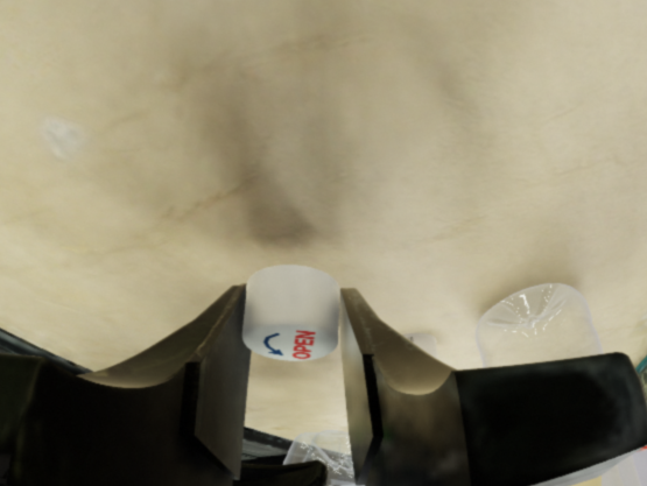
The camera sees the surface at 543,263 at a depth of 18.2 cm.
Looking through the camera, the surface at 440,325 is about 22.5 cm away.
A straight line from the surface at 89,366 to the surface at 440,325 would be 23.2 cm long.
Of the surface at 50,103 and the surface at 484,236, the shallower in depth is the surface at 50,103.
